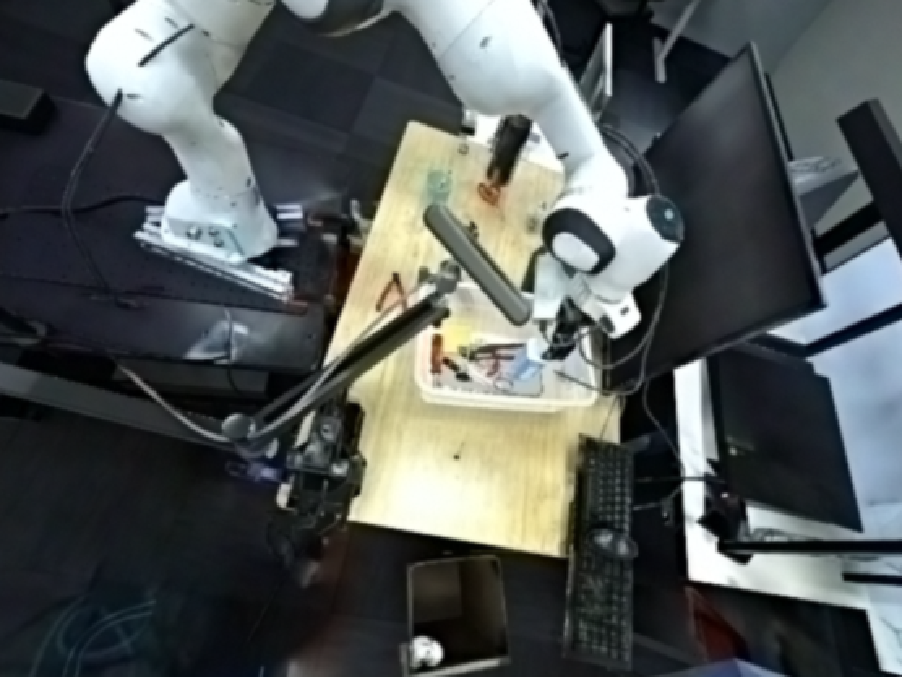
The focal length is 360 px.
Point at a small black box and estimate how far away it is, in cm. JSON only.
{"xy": [10, 96], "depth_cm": 83.2}
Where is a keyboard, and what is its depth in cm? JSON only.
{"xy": [596, 499], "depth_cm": 79.5}
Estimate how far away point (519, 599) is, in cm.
148.0
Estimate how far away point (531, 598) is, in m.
1.49
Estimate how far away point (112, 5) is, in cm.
73.1
